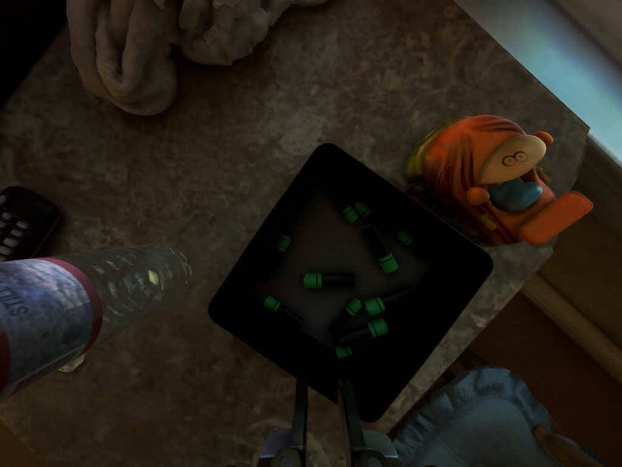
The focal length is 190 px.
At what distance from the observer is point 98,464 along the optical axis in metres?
0.21

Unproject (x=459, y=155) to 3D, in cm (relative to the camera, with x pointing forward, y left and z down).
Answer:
(14.7, -11.4, -6.0)

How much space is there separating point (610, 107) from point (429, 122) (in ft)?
0.84

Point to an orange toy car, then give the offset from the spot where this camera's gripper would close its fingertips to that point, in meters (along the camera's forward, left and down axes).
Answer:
(492,175), offset (0.022, -0.123, -0.138)

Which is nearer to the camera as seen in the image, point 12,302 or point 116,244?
point 12,302

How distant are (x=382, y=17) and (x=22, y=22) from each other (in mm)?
349

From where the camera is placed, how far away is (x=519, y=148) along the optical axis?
0.432 ft

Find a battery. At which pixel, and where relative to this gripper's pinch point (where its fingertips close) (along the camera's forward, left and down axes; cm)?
(343, 280), offset (6.8, -2.4, -5.2)

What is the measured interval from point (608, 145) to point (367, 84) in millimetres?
320

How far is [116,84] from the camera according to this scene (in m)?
0.15

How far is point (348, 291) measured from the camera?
0.650ft

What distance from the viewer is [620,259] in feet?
1.31

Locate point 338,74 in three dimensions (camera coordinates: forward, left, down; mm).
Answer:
(194, -28, -161)

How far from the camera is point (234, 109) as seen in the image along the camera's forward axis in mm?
195

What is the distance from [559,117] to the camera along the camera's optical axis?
0.20m

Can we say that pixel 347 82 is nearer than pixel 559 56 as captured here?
Yes

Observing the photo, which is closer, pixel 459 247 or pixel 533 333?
pixel 459 247

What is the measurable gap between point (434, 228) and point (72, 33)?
1.009 feet

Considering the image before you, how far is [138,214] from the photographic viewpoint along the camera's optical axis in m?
0.20
